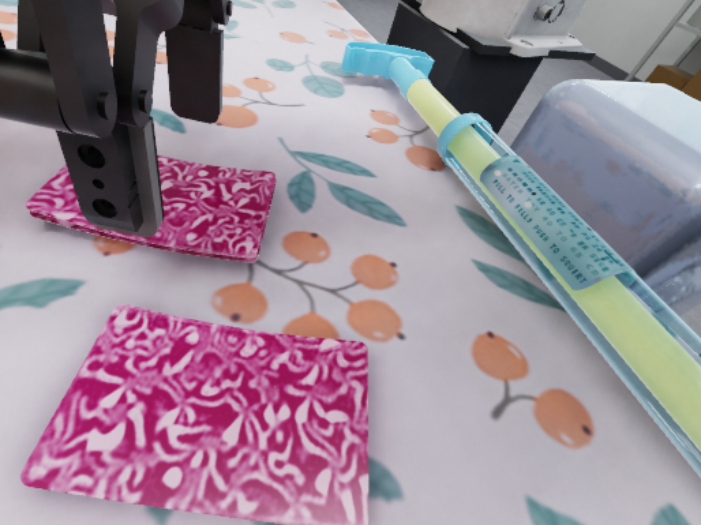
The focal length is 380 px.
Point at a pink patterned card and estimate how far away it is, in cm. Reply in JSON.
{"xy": [154, 416], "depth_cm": 10.9}
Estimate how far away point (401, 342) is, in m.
0.147
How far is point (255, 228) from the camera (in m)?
0.160
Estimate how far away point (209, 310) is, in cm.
13.9
